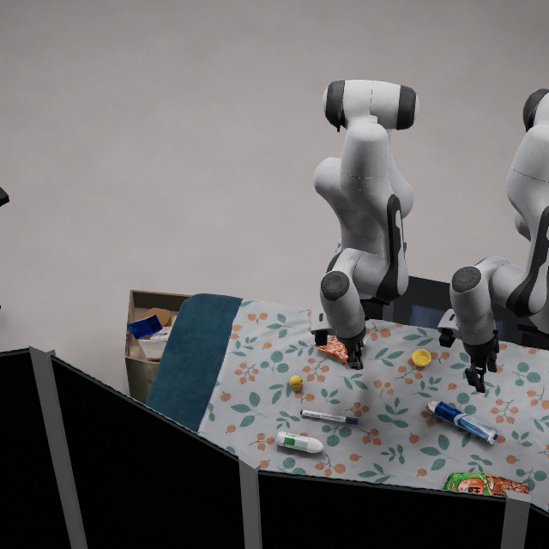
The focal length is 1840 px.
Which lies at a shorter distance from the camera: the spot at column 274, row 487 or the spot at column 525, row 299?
the spot at column 274, row 487
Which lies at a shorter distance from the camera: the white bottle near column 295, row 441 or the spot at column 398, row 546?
the spot at column 398, row 546
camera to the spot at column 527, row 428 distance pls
about 4.43 meters
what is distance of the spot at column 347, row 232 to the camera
about 4.54 meters
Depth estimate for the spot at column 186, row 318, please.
about 4.68 meters
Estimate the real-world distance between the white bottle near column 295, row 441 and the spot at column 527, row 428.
about 0.56 meters
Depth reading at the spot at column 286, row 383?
about 4.54 meters
